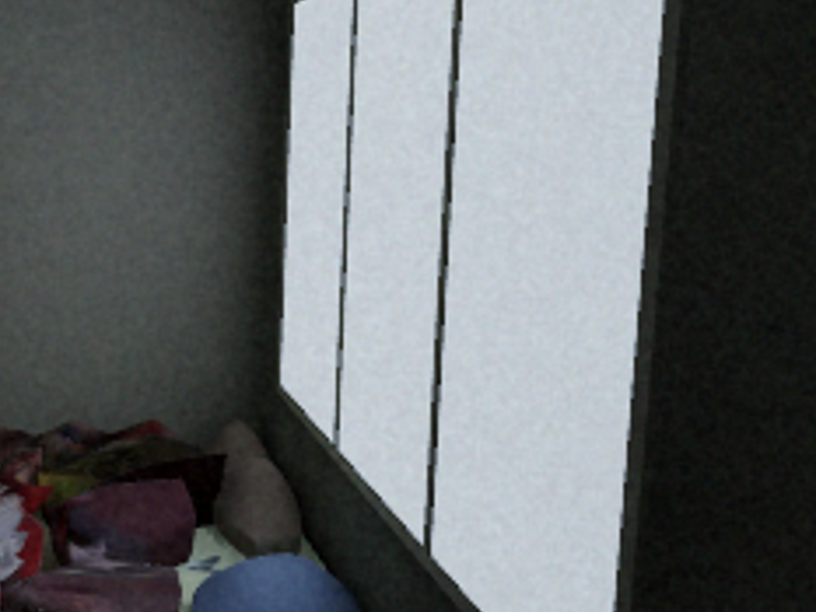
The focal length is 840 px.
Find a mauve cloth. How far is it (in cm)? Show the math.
Position in the image: (141, 536)
Edge pixels: (49, 522), (195, 522)
Apparent size = 195 - 49 = 146 px
Physical size ≈ 40.5 cm
Depth = focal length × physical size / apparent size = 840 × 40.5 / 146 = 233.0 cm
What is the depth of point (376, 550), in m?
2.102
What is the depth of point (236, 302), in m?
3.126
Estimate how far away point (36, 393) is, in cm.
296.7
